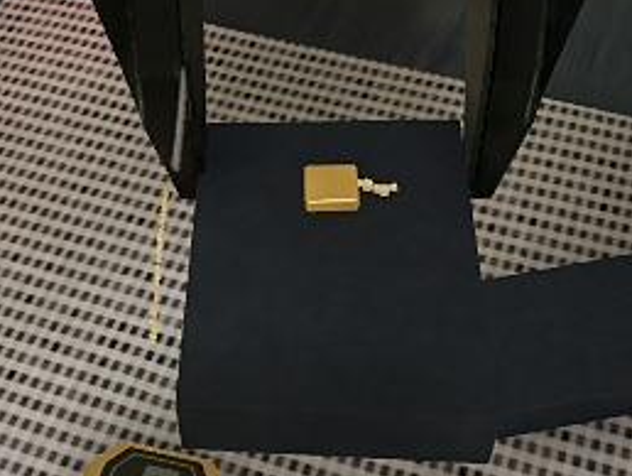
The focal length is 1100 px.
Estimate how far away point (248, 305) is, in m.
0.17
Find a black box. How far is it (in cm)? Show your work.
Pixel: (361, 285)
Endpoints: (186, 290), (482, 290)
Span in pixels = 482 - 186 = 296 px
Real span ≈ 4.6 cm
Distance = focal length · real span / span in pixels = 1100 · 4.6 / 296 = 17.1 cm
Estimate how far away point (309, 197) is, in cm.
18.0
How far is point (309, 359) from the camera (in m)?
0.16
